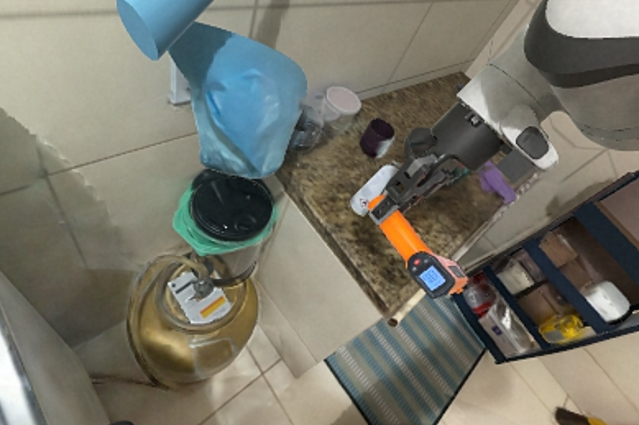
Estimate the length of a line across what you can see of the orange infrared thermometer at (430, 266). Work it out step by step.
Physical size ≈ 14.0 cm
Opposite edges: (384, 220), (457, 293)
Size in the image = √((457 - 384)² + (293 - 220)²) = 103 px
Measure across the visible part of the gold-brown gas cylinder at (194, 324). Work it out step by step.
Physical size ≈ 34.9 cm
Opposite edges: (136, 312), (251, 337)
Size in the image = √((251 - 136)² + (337 - 312)²) = 118 px
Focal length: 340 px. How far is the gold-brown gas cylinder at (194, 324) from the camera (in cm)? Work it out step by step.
Depth = focal length · physical size / size in the image = 340 · 34.9 / 118 = 100.6 cm
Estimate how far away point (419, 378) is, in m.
1.542
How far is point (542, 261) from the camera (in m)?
1.372
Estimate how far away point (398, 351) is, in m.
1.577
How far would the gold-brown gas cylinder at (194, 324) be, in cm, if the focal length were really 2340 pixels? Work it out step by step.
Depth = focal length · physical size / size in the image = 2340 · 34.9 / 118 = 692.1 cm
